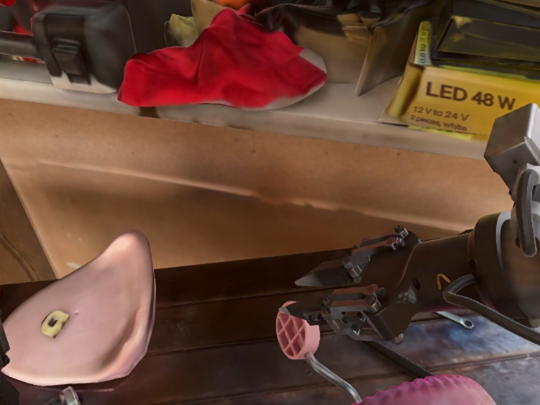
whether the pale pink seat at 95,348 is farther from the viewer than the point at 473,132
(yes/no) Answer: yes
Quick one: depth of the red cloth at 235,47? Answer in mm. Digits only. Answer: 481
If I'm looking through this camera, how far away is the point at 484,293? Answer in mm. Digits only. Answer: 265
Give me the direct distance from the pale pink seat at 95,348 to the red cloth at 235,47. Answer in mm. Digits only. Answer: 423
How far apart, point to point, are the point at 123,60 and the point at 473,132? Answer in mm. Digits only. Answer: 415
